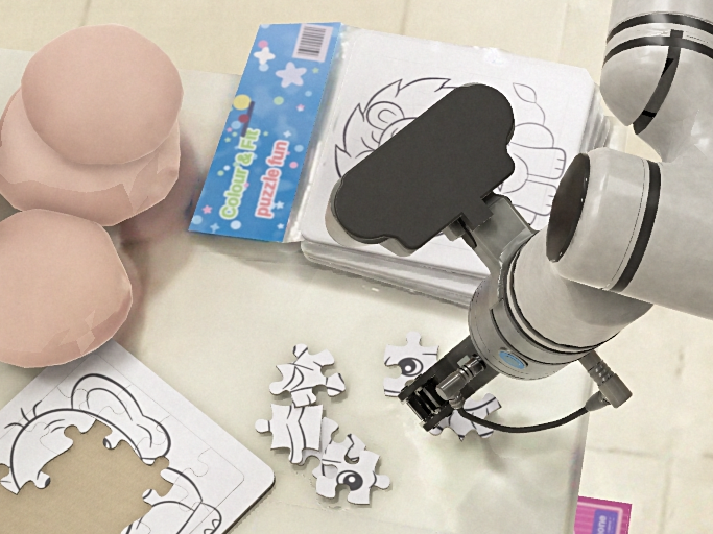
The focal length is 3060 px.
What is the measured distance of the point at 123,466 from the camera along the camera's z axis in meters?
1.585

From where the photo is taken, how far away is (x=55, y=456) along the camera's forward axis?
1.587m

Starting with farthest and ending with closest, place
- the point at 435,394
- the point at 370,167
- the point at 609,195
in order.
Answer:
the point at 435,394
the point at 370,167
the point at 609,195

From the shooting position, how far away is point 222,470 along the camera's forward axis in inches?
62.21

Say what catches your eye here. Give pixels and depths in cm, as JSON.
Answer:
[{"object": "white eye jigsaw tile", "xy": [400, 356], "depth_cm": 161.4}]

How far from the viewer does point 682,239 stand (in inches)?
48.63

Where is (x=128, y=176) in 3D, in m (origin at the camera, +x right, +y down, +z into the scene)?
(-0.120, -0.048, 1.616)

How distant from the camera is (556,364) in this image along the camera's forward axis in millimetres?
1391

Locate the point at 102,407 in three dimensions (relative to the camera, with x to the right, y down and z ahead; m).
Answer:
(-0.133, 0.073, 1.600)

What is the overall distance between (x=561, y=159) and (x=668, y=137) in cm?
37.6

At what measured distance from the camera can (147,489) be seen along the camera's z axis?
1578 millimetres

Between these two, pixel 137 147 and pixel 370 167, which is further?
pixel 137 147

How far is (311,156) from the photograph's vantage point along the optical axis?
1664mm

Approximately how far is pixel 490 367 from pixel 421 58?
0.967 feet

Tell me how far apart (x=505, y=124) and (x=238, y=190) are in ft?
0.985

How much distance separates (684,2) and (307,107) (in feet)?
1.414

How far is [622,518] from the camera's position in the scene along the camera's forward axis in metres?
1.921

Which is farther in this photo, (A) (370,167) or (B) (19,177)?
(B) (19,177)
